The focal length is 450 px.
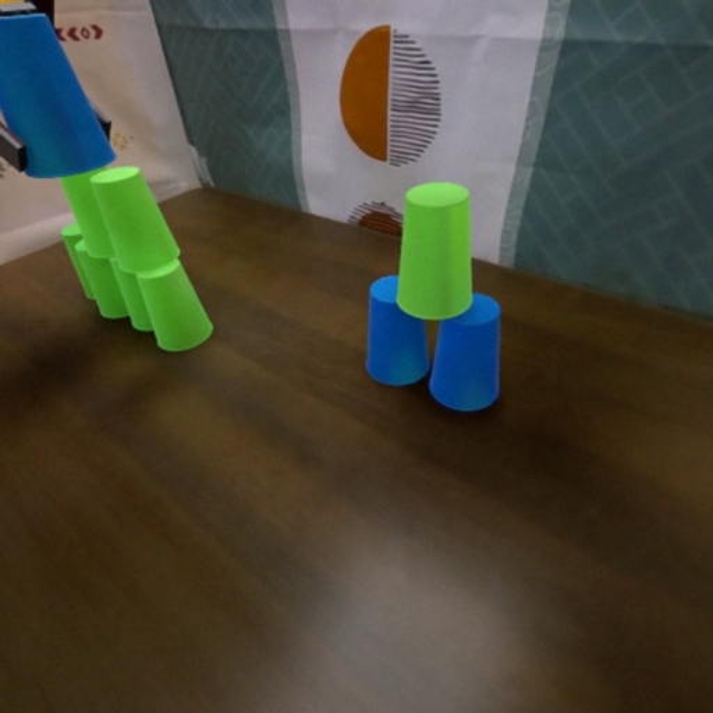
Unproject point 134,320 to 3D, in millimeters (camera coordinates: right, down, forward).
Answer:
(-250, -40, 503)

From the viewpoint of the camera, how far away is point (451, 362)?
0.353 meters

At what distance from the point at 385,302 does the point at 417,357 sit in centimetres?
6.3

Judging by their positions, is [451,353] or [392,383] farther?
[392,383]

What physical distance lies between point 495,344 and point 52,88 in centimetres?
33.9

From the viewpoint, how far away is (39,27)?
0.263 meters

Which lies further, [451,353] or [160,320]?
[160,320]

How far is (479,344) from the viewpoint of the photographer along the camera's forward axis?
1.103 ft

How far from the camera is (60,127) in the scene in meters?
0.283

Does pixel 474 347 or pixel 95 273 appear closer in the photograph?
pixel 474 347

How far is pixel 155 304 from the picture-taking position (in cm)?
44.0

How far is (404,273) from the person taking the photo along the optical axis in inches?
12.96

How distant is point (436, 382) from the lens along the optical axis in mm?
379

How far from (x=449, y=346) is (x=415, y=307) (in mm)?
42

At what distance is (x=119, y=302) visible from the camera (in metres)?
0.521

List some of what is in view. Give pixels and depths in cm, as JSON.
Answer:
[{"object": "green cup", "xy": [447, 220], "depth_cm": 29.2}]

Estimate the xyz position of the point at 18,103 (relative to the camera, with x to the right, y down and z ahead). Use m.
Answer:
(-0.205, -0.153, 0.271)

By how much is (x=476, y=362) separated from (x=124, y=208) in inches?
13.13
